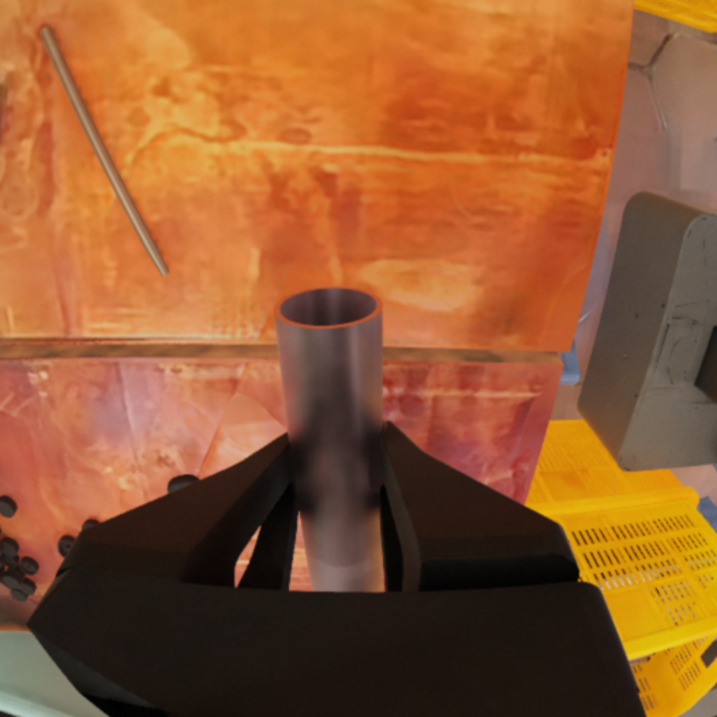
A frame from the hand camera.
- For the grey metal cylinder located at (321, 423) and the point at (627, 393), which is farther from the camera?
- The point at (627, 393).
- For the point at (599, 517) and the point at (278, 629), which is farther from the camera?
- The point at (599, 517).
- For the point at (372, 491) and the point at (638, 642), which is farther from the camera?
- The point at (638, 642).
